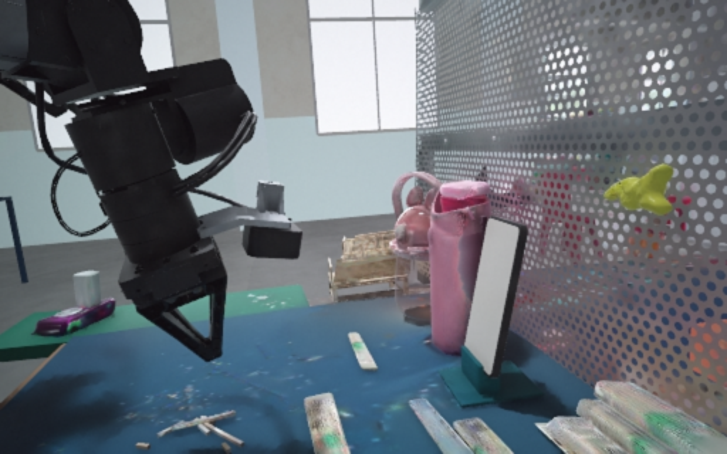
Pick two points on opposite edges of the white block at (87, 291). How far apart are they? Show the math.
Physical size ≈ 5.8 cm
Edges: (87, 271), (87, 307)
Apparent size = 307 - 271 = 36 px
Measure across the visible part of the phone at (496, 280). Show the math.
Physical size ≈ 14.4 cm
Edges: (481, 362), (508, 220)
Apparent size = √((508 - 481)² + (362 - 220)²) = 145 px
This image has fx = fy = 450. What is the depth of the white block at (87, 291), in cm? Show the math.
Distance = focal length · physical size / apparent size = 450 · 5.8 / 36 = 72.5 cm
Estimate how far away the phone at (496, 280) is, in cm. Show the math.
Distance = focal length · physical size / apparent size = 450 · 14.4 / 145 = 44.7 cm
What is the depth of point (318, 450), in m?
0.365
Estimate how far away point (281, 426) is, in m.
0.416
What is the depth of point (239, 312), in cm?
72.5
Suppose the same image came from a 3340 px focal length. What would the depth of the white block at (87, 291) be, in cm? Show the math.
Distance = focal length · physical size / apparent size = 3340 · 5.8 / 36 = 538.1 cm
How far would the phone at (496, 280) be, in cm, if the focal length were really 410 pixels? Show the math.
Distance = focal length · physical size / apparent size = 410 · 14.4 / 145 = 40.7 cm
